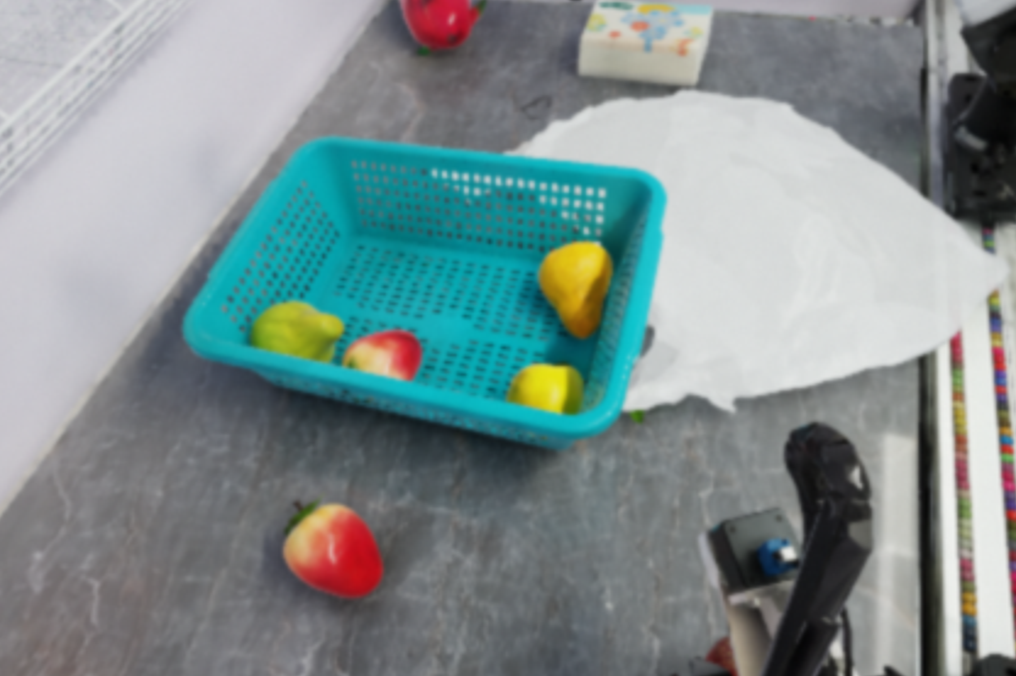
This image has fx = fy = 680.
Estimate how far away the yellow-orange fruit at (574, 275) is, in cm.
58.5
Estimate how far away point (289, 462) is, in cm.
58.8
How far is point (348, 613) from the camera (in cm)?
50.6
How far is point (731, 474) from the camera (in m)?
0.53
